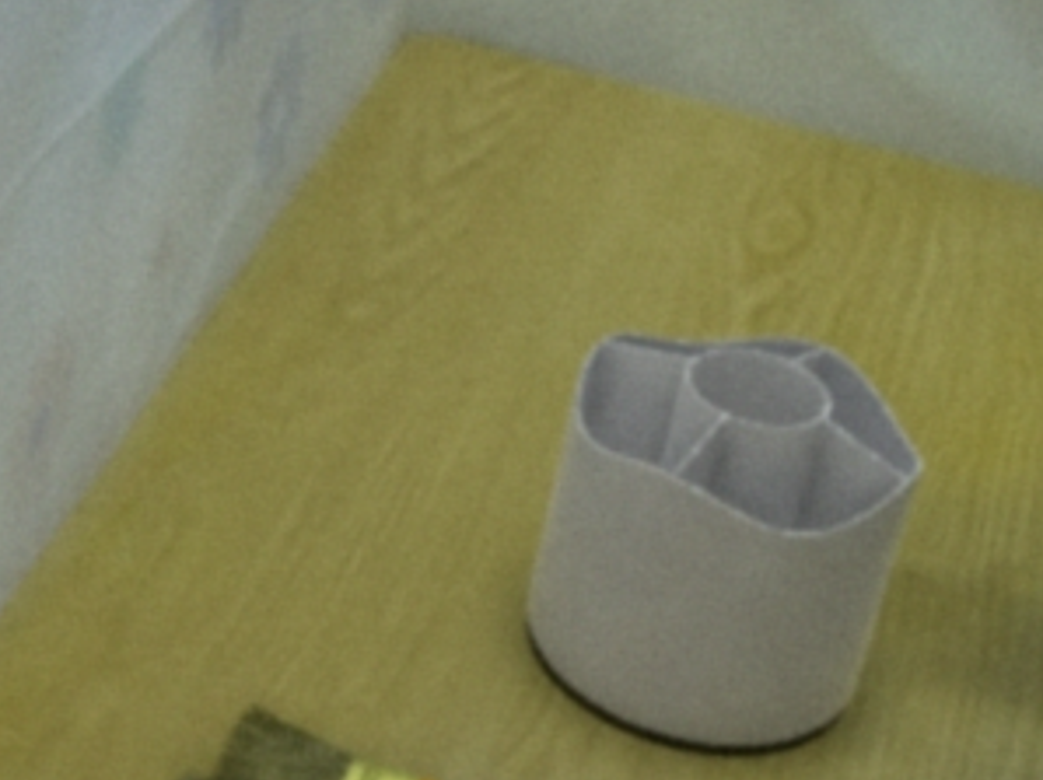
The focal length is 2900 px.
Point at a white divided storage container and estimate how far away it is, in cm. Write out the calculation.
Location: (785, 512)
Edge pixels: (674, 747), (768, 339)
Apparent span = √((768 − 674)² + (747 − 339)²) = 419 px
Physical span ≈ 15.9 cm
Distance from the camera = focal length × physical span ÷ apparent span = 2900 × 15.9 ÷ 419 = 110.0 cm
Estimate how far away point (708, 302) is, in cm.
130.3
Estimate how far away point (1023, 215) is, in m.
1.429
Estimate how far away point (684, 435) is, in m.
1.010
